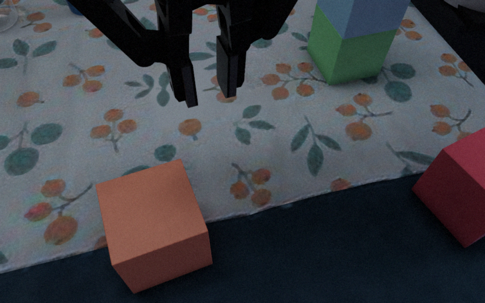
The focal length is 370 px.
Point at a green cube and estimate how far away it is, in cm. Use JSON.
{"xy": [342, 59], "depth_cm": 43.3}
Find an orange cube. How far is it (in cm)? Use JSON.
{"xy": [154, 249], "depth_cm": 26.4}
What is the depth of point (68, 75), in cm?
46.6
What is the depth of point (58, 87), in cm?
45.3
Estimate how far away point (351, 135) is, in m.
0.419
